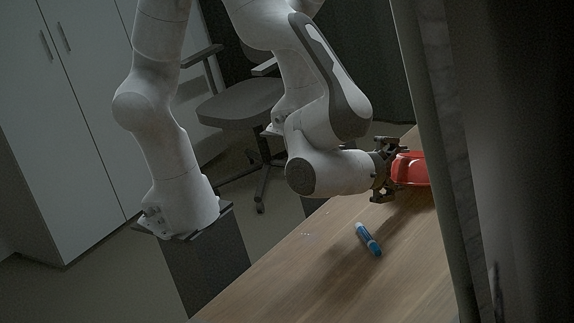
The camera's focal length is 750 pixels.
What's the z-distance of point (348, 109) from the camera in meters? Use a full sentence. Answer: From the look of it, point (348, 109) is 1.32 m from the camera.
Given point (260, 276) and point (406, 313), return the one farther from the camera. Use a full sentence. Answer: As for point (260, 276) and point (406, 313), the farther away is point (260, 276).
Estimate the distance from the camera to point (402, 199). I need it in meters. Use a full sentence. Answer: Point (402, 199) has a depth from the camera of 1.64 m.
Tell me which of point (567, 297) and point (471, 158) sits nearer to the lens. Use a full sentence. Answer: Between point (567, 297) and point (471, 158), the one closer to the camera is point (471, 158).
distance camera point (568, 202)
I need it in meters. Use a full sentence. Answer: From the lens, point (568, 202) is about 0.82 m away.
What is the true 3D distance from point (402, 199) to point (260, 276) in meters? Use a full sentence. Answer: The straight-line distance between point (402, 199) and point (260, 276) is 0.36 m.
